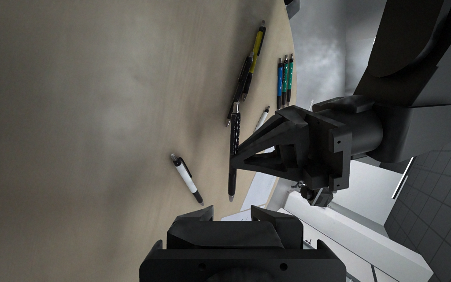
Sideways distance, fingertips to the green writing utensil at (288,98)? I need it in cm.

18.8 to the right

How far does the camera sit from the blue writing instrument at (279,82)? I need it in cm. Digits only.

34.4

Which is nearer the fingertip pads, the white writing instrument at (197,194) or the yellow writing instrument at (247,84)?

white writing instrument

Can you see if the green writing instrument at (285,81) is left of the fingertips?

no

what sideways move puts the gripper in line with the blue writing instrument at (279,82)? I need it in cm.

13.1 to the right

Which way and how far, horizontally and vertically, to line the fingers up with the point at (199,20)? I need it in cm.

4.1 to the left, 24.0 up

Teleop here — fingers closer to the point at (236,71) or the point at (144,204)?

point at (144,204)

How far does the arm still need to advance before the fingertips are even with the green writing instrument at (285,81)? I need it in cm. Digits only.

20.3

